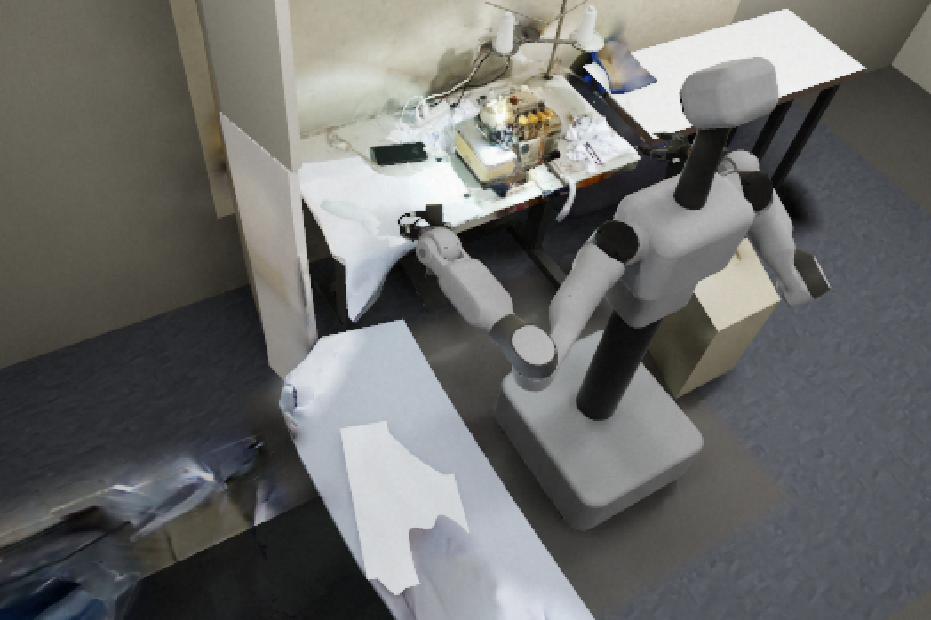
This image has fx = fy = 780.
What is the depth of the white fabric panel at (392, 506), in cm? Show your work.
True size ≈ 26.1 cm
Edge pixels: (355, 513), (459, 494)
Size in the image = √((459 − 355)² + (513 − 494)²) = 106 px
Distance = focal length × true size ÷ size in the image = 780 × 26.1 ÷ 106 = 192.1 cm
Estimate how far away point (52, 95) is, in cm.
208.3
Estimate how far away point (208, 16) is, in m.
1.675
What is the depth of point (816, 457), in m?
2.711
